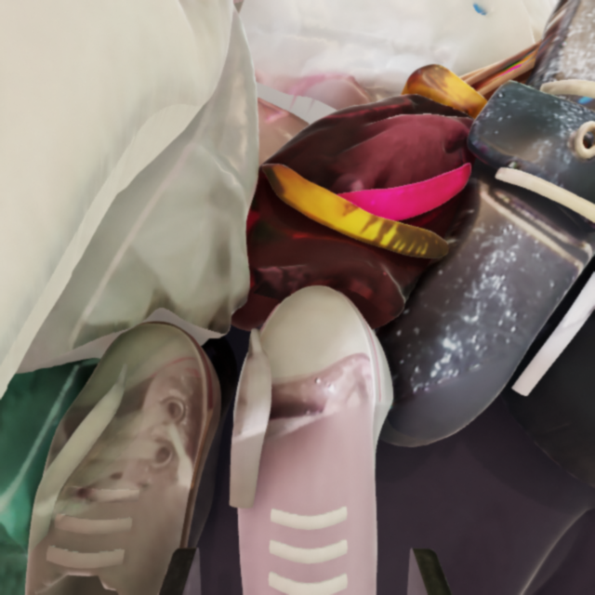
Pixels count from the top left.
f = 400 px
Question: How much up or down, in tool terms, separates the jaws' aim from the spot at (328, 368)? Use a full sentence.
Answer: Seen from the wrist camera, the spot at (328, 368) sits off the gripper axis vertically, at 6.0 cm up.

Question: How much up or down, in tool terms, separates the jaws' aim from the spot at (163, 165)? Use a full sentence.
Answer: Seen from the wrist camera, the spot at (163, 165) sits off the gripper axis vertically, at 12.7 cm up.

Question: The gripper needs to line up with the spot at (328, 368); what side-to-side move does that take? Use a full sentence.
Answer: Lining my fingers up with the spot at (328, 368) takes a sideways move of 0.8 cm to the right.

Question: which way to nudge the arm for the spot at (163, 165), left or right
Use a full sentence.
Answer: From the hand's current position, the spot at (163, 165) is to the left.

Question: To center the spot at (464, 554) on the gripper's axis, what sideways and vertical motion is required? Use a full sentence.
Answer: The gripper should go 9.3 cm to the right and 7.7 cm down.

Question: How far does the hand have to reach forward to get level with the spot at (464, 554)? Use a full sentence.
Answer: In the pointing direction, the distance still to close between the jaws and the spot at (464, 554) is 8.7 cm.

